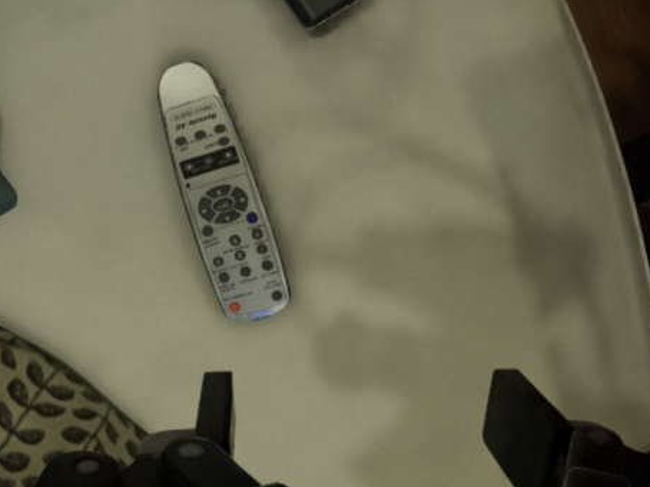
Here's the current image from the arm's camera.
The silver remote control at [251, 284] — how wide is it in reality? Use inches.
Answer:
1.8
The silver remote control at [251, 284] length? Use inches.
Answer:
6.6
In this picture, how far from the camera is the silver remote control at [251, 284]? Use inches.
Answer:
15.9
